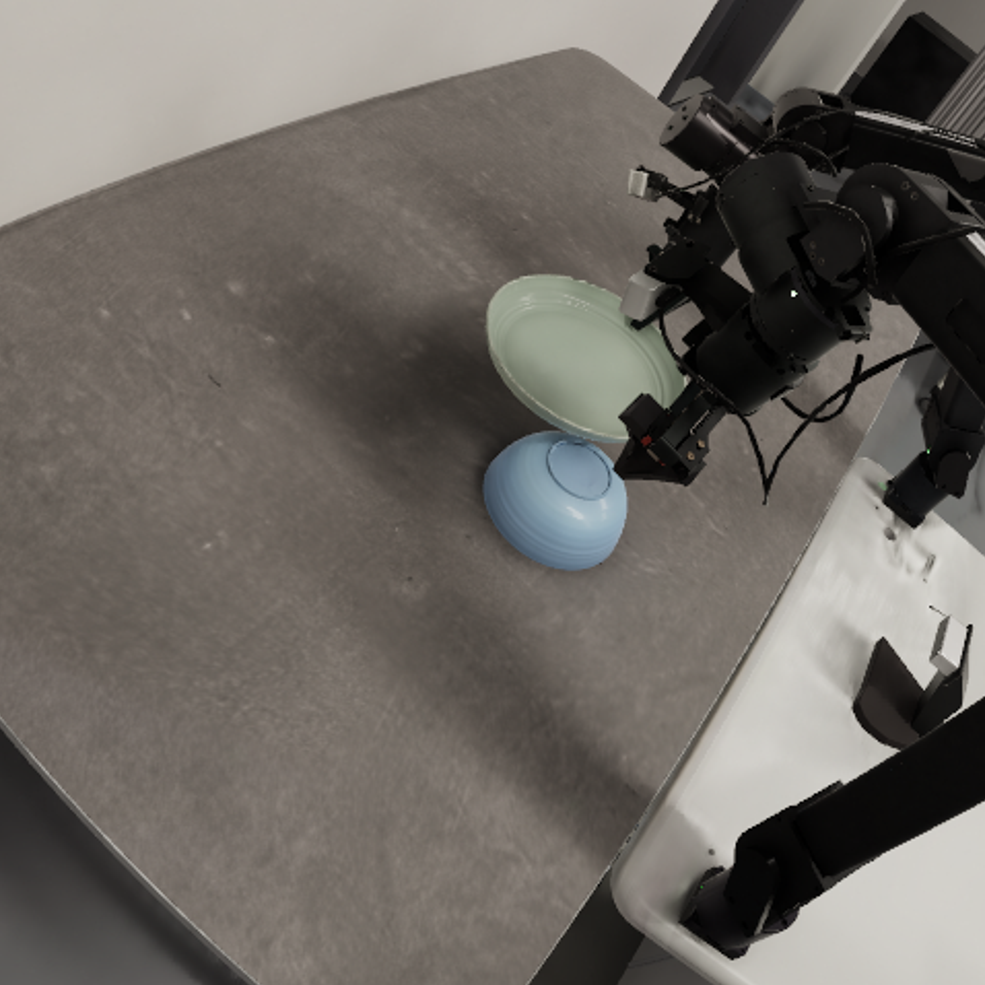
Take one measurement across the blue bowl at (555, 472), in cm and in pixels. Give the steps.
Real span ≈ 12.9 cm
Edges: (490, 465), (622, 531)
Span in the image = √((622 − 490)² + (531 − 465)²) = 148 px
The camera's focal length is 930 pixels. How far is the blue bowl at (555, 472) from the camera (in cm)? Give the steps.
Depth = focal length × real span ÷ span in the image = 930 × 12.9 ÷ 148 = 81.1 cm
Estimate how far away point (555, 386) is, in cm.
81.0
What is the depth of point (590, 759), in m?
0.681
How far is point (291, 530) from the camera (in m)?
0.693
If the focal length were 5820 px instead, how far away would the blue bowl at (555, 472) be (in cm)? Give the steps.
Depth = focal length × real span ÷ span in the image = 5820 × 12.9 ÷ 148 = 507.3 cm
